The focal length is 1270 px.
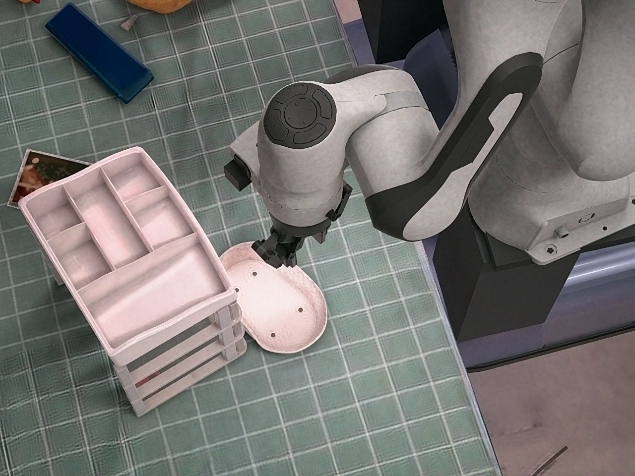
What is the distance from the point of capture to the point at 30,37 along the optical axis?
175.5cm

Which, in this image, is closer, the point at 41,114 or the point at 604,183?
the point at 604,183

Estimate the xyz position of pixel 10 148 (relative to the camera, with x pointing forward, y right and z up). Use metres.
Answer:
(1.689, -0.409, 0.119)

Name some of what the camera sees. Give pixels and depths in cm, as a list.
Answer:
- dark blue case (133, 75): 169.8 cm
- drawer organizer (153, 319): 139.9 cm

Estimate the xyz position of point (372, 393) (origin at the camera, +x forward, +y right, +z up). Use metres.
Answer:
(1.563, 0.068, -0.191)

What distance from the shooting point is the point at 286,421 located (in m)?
1.549

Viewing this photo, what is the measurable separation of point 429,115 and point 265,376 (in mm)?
457

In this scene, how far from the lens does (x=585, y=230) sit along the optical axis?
5.328 ft

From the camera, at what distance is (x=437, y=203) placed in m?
1.215

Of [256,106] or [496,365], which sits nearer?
[256,106]

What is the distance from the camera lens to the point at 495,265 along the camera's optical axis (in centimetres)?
161.3

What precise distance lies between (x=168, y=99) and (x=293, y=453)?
51.5 cm

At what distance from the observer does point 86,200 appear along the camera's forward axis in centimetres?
145.4

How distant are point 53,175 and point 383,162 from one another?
1.981 feet

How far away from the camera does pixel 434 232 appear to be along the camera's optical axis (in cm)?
125.4

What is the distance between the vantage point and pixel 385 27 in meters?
2.021

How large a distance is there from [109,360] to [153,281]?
0.205 meters

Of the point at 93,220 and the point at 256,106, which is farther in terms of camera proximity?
the point at 256,106
